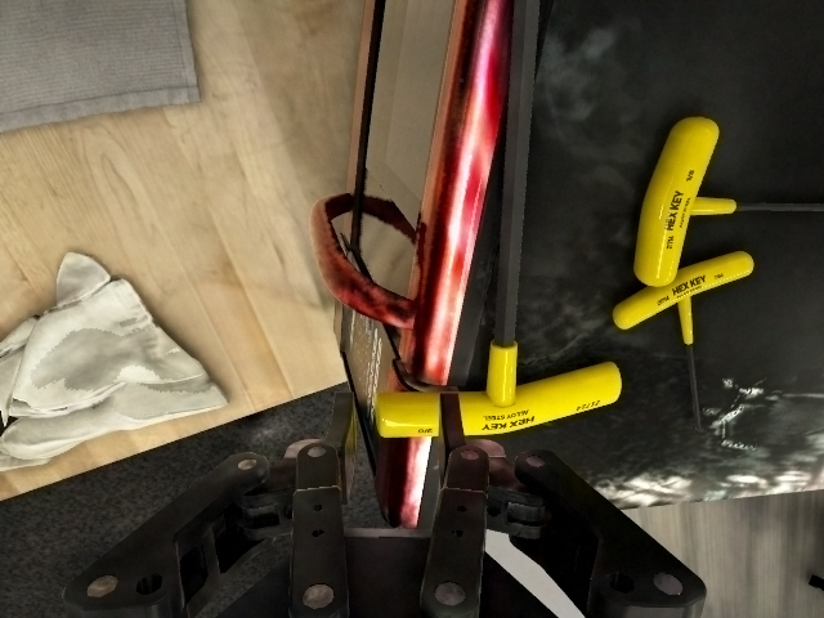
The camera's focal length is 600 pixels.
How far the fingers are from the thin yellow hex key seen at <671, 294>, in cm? The distance separating the thin yellow hex key seen at <671, 294> from the fingertips is 16.9 cm.
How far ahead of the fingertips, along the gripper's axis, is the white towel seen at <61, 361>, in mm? Measured along the approach axis, the fingertips are short of the white towel seen at <61, 361> by 284 mm.
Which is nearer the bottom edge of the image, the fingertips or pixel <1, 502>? Pixel <1, 502> is nearer the bottom of the image than the fingertips.
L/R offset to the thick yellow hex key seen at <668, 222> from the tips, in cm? In the left-right direction, the thick yellow hex key seen at <668, 222> is displaced from the claw by 12.5 cm right.
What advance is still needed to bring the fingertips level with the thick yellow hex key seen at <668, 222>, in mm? For the fingertips to be even with the thick yellow hex key seen at <668, 222>, the arm must advance 82 mm.
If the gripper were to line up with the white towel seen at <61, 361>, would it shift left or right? With respect to the fingers, the white towel seen at <61, 361> is located on the left.
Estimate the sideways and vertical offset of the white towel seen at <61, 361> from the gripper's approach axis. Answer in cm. The alignment correction needed for the white towel seen at <61, 361> in the end effector's frame is 30.1 cm left and 10.6 cm down.
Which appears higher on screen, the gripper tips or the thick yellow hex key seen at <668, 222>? The thick yellow hex key seen at <668, 222> is higher in the photo.
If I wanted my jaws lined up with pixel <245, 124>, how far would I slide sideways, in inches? The off-center distance of pixel <245, 124> from the gripper centerline is 5.4 in left.
